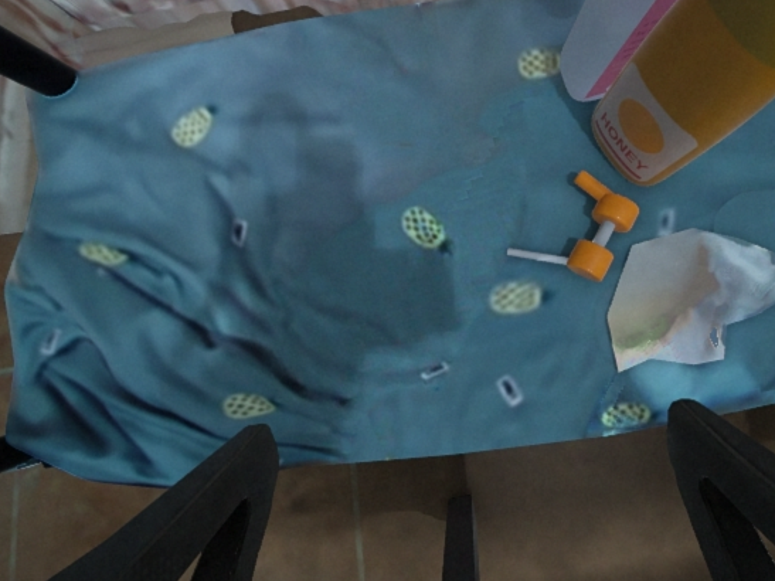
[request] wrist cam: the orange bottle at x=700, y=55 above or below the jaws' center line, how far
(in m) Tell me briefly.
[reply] Around 0.074 m up, I think.
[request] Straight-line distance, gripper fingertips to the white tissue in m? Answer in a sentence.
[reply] The white tissue is 0.308 m away.
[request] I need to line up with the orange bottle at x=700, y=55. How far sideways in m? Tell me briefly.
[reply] For the orange bottle at x=700, y=55: 0.126 m right.
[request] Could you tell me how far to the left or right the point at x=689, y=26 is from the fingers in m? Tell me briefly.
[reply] For the point at x=689, y=26: 0.118 m right.
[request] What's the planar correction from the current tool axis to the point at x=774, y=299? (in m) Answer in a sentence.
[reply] It's 0.257 m right and 0.106 m down.
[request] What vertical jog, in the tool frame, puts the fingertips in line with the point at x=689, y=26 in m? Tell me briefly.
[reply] Target offset 0.087 m up.
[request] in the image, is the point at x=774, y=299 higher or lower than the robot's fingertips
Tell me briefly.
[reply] The point at x=774, y=299 is higher in the image.
